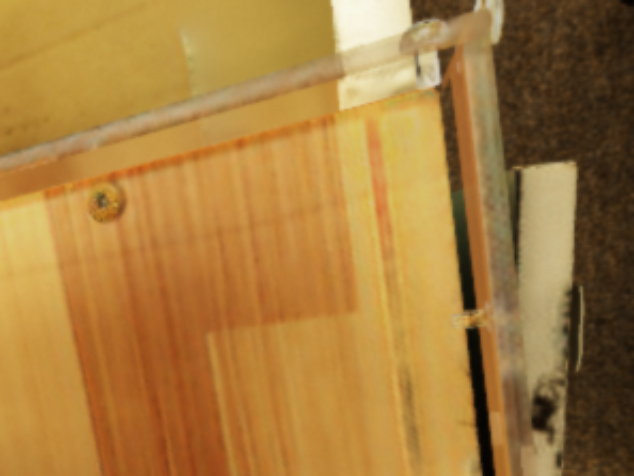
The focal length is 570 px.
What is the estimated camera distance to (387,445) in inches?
4.28

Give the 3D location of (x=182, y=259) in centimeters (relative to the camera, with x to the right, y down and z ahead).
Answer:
(-2.7, 0.4, 11.1)

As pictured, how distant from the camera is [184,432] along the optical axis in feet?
0.37

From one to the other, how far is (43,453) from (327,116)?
3.68 inches

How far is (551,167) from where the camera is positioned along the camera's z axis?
117mm

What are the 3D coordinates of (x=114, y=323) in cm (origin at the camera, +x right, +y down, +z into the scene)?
(-4.3, 1.8, 11.3)

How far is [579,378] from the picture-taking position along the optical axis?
24.35 inches

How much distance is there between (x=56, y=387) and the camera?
0.11m

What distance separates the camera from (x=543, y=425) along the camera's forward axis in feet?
0.38

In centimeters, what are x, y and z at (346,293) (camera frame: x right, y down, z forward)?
(0.4, 1.1, 10.9)

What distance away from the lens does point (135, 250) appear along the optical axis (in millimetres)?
112

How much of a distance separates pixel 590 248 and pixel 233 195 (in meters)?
0.56

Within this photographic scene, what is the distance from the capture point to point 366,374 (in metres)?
0.11

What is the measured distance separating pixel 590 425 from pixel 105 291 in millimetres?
609

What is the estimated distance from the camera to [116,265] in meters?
0.11
